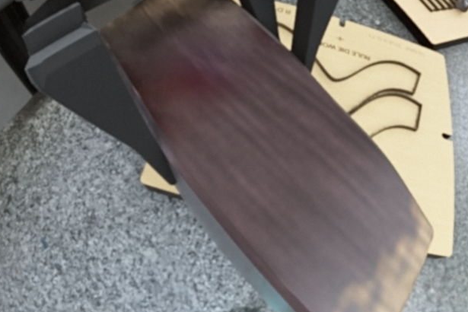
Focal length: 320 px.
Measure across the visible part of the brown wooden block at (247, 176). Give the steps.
Actual span ≈ 7.6 cm
Edge pixels: (196, 219), (337, 102)
Apparent span = √((337 - 196)² + (219 - 102)²) = 183 px
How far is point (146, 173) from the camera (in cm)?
23.6
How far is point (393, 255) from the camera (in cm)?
9.9
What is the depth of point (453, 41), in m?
0.358
